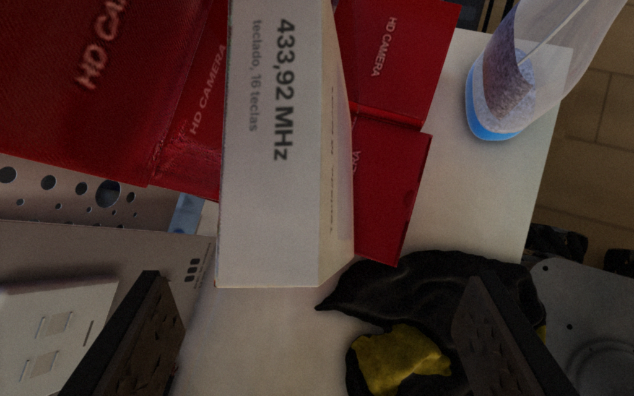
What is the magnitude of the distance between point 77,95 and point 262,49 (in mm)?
62

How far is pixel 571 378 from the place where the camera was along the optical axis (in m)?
0.75

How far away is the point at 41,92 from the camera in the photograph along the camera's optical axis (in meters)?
0.09

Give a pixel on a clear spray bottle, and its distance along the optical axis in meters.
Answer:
(573, 35), 0.215 meters

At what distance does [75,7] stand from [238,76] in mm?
49

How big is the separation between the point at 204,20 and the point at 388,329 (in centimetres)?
32.3

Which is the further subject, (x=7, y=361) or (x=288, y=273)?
(x=7, y=361)

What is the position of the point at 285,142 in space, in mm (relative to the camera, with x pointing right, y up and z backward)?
(-11, 20, -117)

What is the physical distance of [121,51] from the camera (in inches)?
4.36

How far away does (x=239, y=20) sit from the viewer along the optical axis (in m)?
0.12

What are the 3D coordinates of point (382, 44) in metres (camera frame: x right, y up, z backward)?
(0.058, 0.136, -0.292)

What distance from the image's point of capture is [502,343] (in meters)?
0.07

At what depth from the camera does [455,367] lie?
33.6cm

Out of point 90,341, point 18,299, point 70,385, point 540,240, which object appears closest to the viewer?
point 70,385

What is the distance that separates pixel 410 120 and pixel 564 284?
75.9 cm

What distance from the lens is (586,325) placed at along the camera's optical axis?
76.5 centimetres

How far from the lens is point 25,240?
7.88 inches

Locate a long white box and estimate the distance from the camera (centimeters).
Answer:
(275, 73), 12.0 centimeters

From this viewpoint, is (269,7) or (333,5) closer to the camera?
(269,7)
